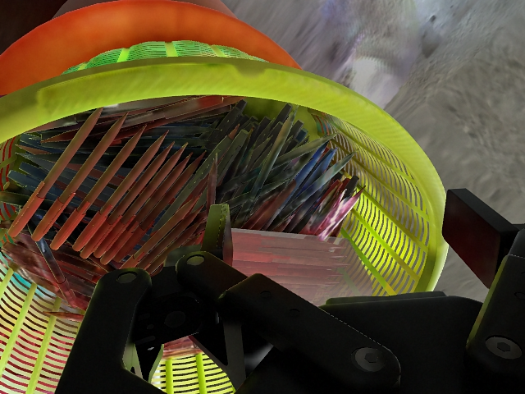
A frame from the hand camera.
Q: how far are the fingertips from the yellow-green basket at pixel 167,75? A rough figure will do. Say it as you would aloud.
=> Nine centimetres.
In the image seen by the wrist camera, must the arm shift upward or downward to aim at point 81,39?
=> Up.
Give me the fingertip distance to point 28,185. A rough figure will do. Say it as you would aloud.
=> Twenty-eight centimetres.
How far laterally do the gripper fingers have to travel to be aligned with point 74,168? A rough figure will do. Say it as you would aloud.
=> Nineteen centimetres to the left.
